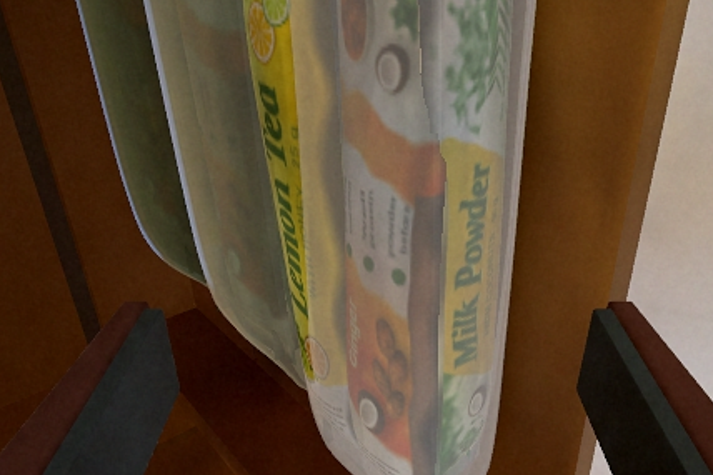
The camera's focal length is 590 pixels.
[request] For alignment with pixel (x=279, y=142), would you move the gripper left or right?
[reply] Left
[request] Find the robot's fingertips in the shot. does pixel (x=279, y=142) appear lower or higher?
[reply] Higher
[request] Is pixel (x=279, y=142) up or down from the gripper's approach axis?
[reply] Up
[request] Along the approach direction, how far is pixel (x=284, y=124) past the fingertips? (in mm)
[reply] 74 millimetres
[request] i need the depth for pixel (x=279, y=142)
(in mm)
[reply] 183 millimetres
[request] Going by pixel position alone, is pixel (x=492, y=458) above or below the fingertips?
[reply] Below
